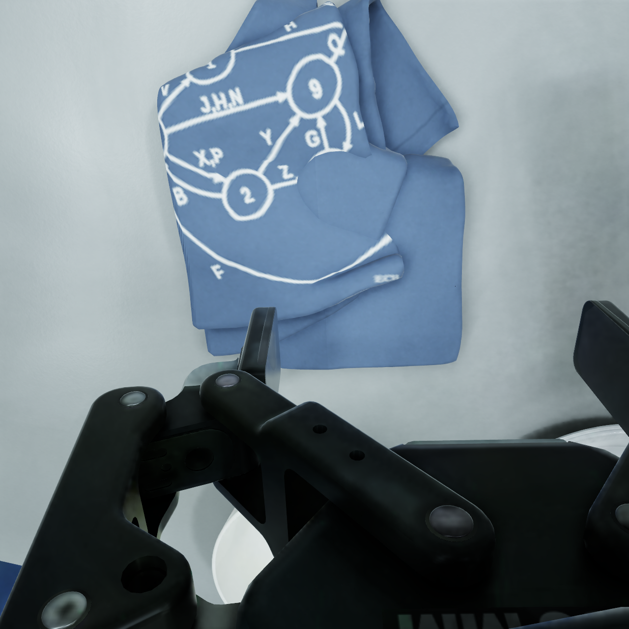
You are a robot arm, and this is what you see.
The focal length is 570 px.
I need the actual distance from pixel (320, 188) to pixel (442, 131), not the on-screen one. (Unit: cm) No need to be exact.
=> 8 cm
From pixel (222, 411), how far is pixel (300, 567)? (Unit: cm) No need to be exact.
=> 4 cm
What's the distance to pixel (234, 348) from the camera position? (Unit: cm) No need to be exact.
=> 39 cm
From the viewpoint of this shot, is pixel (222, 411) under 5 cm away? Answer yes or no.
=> no
